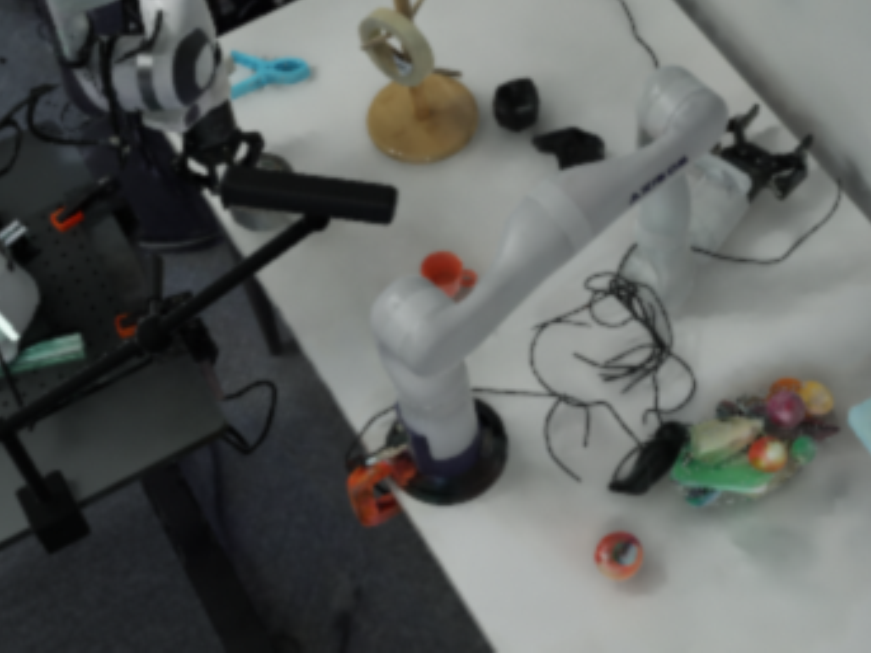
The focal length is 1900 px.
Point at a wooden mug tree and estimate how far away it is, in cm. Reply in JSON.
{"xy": [445, 115], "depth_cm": 277.1}
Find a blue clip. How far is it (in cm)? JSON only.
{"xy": [278, 72], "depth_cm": 282.0}
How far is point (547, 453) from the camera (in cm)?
246.7
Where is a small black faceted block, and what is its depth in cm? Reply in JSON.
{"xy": [511, 95], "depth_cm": 274.3}
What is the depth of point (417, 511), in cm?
242.8
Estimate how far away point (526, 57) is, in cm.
284.6
